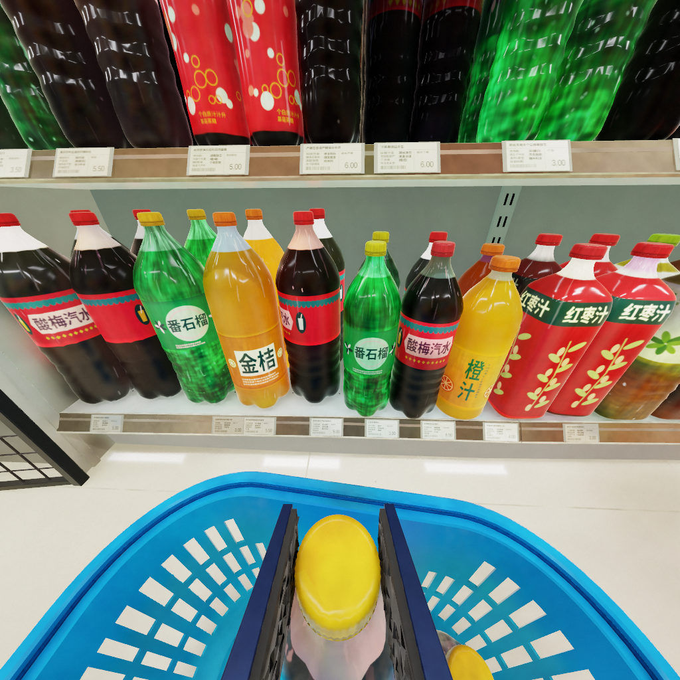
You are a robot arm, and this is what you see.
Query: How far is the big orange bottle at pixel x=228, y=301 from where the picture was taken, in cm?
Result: 33.4
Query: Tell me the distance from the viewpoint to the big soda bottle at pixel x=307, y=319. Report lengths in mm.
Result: 363
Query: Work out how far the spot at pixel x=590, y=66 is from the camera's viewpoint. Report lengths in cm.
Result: 21.1
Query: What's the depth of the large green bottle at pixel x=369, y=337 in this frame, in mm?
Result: 342
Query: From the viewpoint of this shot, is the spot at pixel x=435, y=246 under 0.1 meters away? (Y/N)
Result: N
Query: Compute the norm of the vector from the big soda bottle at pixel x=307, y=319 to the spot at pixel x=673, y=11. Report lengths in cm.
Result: 44.2
